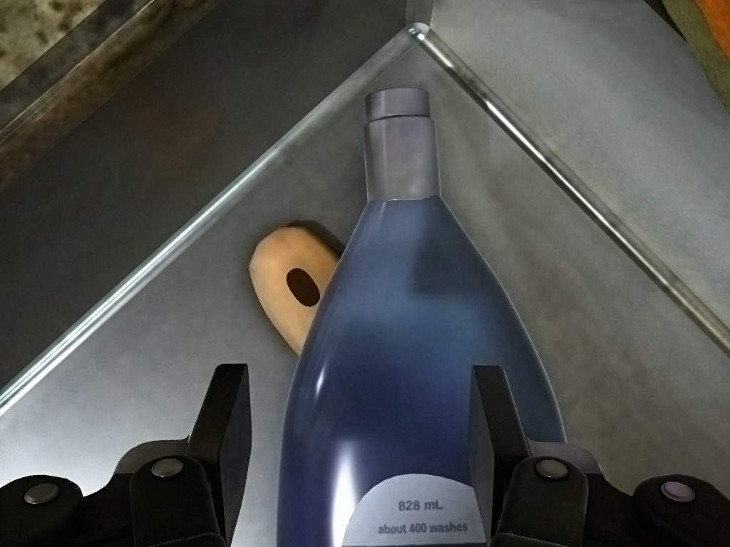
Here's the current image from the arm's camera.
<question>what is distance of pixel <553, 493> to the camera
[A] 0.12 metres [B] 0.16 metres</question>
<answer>A</answer>
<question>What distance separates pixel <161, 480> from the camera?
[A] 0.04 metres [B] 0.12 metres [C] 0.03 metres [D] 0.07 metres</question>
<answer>B</answer>
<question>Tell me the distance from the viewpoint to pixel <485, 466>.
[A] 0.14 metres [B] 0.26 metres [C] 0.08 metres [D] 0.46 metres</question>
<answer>A</answer>
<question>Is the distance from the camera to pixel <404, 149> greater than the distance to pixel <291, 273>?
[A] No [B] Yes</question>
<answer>A</answer>
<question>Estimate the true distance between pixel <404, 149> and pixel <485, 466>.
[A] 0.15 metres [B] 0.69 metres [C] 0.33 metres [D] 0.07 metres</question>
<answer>A</answer>
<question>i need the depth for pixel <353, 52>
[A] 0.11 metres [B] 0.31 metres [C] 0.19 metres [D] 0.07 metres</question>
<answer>B</answer>
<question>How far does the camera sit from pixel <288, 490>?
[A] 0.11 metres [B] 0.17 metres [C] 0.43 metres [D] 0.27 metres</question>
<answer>D</answer>
